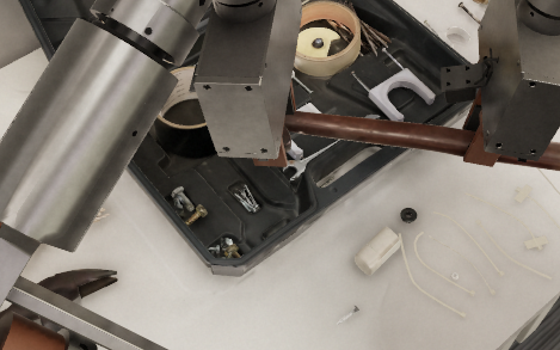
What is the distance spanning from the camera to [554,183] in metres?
0.85

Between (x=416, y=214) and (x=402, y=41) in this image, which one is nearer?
(x=416, y=214)

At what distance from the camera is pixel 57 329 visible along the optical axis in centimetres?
73.3

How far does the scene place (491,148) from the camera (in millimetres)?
620

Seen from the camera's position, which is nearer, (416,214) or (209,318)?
(209,318)

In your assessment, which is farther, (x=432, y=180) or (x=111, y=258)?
(x=432, y=180)

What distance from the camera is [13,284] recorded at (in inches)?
14.82

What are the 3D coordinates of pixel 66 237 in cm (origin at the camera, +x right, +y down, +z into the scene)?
(-10.0, 2.9, 37.8)

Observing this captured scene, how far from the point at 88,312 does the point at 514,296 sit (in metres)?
0.49

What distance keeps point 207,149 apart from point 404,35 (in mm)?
273

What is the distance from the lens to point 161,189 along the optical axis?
2.691 feet

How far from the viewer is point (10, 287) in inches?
14.80

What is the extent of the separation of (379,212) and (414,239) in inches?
1.83

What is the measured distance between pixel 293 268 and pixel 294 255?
14 millimetres

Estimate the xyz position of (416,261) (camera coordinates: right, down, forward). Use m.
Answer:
(0.135, 0.085, 0.804)

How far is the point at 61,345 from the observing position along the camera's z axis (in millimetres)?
398

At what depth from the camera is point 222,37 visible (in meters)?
0.52
